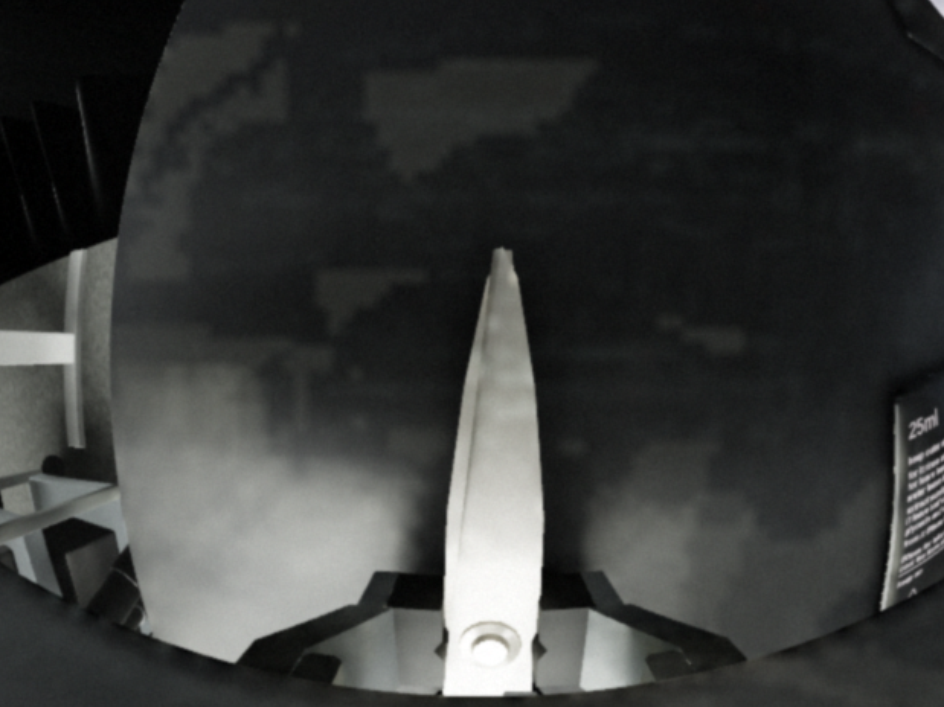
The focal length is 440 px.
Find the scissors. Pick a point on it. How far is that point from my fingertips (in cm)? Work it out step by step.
Where the fingertips would meet: pixel (488, 601), depth: about 8.4 cm
Scissors: pixel (488, 549), depth: about 6.9 cm
Forward = object depth - fingertip depth = 6.9 - 8.4 = -1.5 cm
Right of the fingertips: about 0.0 cm
Down from the fingertips: about -1.9 cm
Distance = sqrt(forward^2 + right^2 + down^2) = sqrt((-1.5)^2 + 0.0^2 + (-1.9)^2) = 2.4 cm
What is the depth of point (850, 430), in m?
0.090
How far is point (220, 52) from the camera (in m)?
0.090
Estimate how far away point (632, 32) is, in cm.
9.0
